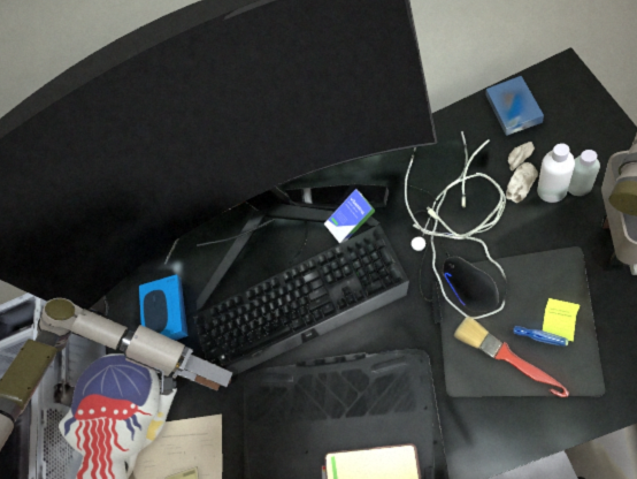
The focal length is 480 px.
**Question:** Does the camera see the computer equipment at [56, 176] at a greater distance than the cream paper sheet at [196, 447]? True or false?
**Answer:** false

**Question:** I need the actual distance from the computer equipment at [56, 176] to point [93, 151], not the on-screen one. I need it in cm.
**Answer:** 7.2 centimetres

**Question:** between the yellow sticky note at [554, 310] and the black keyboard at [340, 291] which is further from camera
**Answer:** the black keyboard

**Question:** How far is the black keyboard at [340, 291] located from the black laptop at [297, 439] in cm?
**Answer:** 28.3 centimetres

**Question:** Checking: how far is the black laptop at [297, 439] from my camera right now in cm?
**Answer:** 85.7 centimetres

